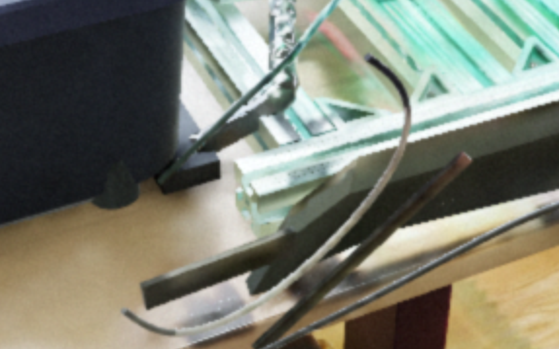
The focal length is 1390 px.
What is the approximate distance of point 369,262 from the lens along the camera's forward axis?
826 millimetres

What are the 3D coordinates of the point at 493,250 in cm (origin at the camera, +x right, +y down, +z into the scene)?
(12.8, 4.6, 84.2)

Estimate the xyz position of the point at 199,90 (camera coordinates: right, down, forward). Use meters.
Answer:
(-0.056, -0.058, 0.966)

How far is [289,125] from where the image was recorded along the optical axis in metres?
0.871

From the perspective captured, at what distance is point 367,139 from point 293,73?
0.070 m

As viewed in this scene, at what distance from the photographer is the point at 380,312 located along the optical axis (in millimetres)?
1287

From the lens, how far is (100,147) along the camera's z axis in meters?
0.827

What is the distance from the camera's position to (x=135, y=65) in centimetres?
79.4

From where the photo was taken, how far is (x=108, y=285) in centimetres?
81.4

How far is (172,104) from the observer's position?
84.4cm

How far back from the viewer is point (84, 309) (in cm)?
79.9

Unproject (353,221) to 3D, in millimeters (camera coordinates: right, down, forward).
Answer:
(39, 25, 735)

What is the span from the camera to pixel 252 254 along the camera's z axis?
2.572 ft
